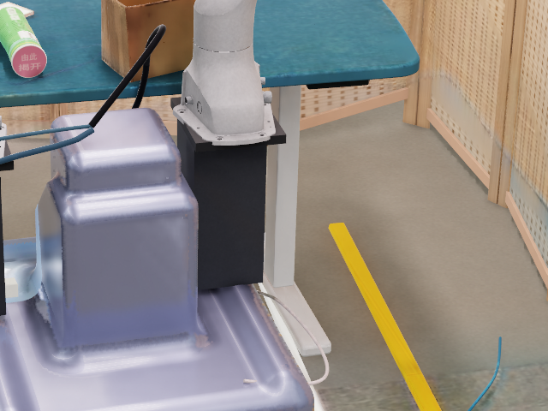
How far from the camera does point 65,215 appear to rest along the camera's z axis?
333.2 cm

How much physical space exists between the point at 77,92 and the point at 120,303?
473 millimetres

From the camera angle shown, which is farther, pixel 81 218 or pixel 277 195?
pixel 277 195

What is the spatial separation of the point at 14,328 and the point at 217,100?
1.900 ft

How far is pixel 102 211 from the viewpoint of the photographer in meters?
3.34

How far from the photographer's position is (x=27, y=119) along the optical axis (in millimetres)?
5087

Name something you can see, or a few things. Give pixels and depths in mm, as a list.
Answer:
- green chips can (12,23): 3773 mm

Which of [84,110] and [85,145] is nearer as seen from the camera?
[85,145]

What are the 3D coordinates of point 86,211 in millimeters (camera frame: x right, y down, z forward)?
(-329, 11, 3330)

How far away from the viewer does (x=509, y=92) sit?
4.71m

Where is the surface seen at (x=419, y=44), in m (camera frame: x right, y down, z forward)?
(0.394, -0.436, 5.160)

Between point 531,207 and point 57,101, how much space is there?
1.41m

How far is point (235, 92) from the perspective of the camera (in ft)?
11.32

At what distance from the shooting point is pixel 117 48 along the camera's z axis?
3.70m

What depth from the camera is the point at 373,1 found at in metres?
4.11

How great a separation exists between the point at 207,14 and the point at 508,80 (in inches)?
57.16

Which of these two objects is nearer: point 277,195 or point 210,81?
point 210,81

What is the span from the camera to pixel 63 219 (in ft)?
10.94
